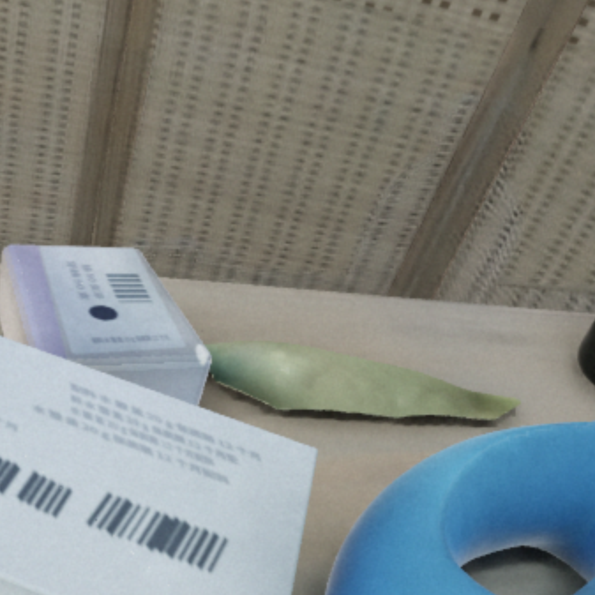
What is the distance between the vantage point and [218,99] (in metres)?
0.997

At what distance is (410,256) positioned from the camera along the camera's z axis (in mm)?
1145

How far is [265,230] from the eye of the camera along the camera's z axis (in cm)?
109.3

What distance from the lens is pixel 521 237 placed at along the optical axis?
1.066 meters

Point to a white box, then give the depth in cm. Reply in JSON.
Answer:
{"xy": [138, 583], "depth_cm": 11.9}

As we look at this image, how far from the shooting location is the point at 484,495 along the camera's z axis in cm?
18.9

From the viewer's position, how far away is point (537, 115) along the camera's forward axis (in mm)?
1039

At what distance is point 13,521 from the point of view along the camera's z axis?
0.400ft

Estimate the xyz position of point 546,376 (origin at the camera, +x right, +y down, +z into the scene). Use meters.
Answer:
(0.108, 0.038, 0.359)

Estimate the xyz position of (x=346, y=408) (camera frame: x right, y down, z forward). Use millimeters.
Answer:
(17, 41, 277)

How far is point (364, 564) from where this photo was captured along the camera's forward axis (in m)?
0.160
